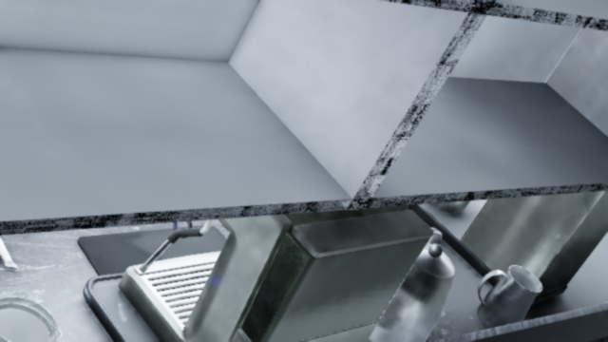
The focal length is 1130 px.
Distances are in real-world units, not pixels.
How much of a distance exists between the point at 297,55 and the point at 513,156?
48.7 cm

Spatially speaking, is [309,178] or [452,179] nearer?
[309,178]

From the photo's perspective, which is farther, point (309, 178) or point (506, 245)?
point (506, 245)

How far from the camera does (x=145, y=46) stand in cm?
147.5

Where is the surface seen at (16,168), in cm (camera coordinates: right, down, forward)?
(-29.3, -0.2, 115.0)

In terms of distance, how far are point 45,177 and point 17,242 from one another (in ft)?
2.32

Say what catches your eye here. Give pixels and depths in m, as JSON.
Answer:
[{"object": "drip tray grid", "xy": [161, 294], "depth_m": 1.783}, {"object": "milk jug", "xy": [523, 291], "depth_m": 2.266}]

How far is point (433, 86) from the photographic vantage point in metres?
1.40

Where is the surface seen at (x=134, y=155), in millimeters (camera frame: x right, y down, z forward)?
(-192, -18, 1277)

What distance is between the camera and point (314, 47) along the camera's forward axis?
4.855 feet

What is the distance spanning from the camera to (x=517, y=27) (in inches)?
79.04

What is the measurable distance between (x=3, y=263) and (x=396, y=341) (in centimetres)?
71.3

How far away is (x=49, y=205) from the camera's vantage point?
3.694ft

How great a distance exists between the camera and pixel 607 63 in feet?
6.96

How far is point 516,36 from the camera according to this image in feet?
6.65

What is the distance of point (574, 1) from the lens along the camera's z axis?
152.2cm

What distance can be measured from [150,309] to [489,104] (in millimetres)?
683

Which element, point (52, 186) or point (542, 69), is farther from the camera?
point (542, 69)
